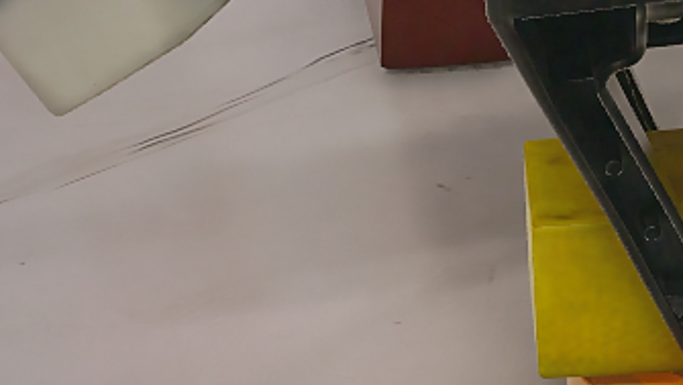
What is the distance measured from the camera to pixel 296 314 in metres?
0.266

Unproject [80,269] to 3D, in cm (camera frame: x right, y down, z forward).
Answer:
(-6.0, 1.8, 29.4)

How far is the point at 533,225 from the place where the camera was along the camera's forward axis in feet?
0.630

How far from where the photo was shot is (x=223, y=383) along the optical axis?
248 mm

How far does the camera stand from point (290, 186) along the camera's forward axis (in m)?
0.318

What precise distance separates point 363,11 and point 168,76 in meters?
0.070

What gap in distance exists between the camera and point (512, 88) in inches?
13.85

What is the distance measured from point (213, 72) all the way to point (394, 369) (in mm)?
168

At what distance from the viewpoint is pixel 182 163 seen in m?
0.336

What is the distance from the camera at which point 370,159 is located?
12.79 inches

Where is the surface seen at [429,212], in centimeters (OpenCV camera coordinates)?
(2.0, 0.5, 29.7)

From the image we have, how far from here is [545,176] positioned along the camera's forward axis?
0.204 m

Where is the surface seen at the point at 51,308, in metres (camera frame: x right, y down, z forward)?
(-0.064, 0.026, 0.281)

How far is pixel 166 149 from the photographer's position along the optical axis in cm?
34.5

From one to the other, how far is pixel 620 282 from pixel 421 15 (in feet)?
0.586
